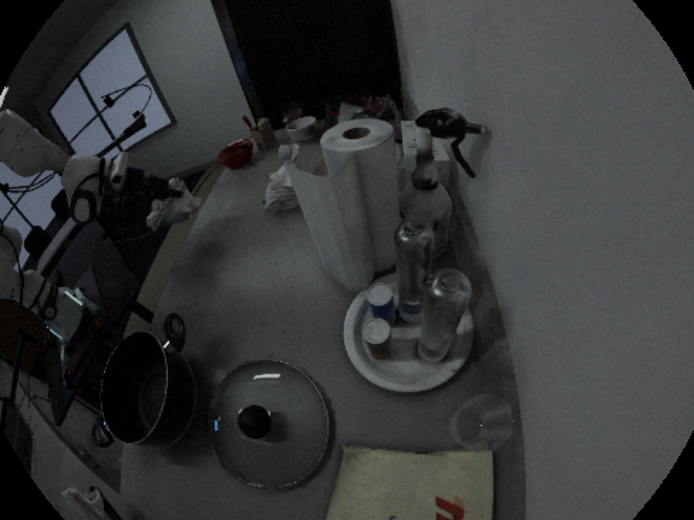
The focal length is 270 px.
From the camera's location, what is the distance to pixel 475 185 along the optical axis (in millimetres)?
393

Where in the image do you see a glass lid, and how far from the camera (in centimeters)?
(268, 408), 38.2 centimeters

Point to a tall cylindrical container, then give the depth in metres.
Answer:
(448, 314), 0.257 metres

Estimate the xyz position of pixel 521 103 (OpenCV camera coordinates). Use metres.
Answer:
(0.175, -0.158, 0.194)

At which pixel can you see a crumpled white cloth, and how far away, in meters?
(175, 212), 0.600 meters

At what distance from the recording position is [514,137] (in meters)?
0.230

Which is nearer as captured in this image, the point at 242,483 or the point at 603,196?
the point at 603,196

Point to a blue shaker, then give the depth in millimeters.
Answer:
[383,294], 408 millimeters

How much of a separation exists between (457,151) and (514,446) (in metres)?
0.410

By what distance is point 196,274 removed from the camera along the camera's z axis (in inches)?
25.66

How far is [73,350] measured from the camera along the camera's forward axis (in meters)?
0.483

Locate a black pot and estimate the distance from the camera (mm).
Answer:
[152,382], 466 mm

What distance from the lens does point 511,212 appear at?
27.7cm

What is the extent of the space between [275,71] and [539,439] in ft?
4.612

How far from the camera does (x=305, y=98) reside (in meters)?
1.076

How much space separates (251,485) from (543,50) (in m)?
0.667

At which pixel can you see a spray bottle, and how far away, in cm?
[417, 195], 43.5 cm

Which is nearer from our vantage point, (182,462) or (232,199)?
(182,462)

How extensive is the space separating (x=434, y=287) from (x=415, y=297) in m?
0.134

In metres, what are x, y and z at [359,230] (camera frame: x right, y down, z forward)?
(0.018, -0.043, 0.390)

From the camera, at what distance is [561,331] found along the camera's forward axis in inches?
7.14

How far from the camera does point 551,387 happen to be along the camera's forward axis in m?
0.188

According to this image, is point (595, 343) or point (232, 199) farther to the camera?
point (232, 199)
